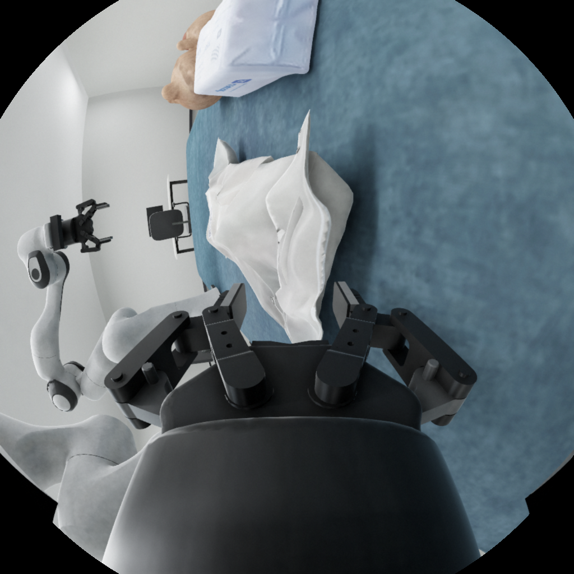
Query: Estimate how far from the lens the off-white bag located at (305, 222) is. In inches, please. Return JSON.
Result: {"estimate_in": 6.0}
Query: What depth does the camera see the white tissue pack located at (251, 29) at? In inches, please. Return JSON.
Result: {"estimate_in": 4.5}
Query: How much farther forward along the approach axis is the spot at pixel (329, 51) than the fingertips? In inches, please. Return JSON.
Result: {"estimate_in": 2.3}
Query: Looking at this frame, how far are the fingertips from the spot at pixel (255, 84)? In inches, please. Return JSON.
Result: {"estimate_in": 11.3}
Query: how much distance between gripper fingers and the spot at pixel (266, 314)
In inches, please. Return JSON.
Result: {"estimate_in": 9.2}
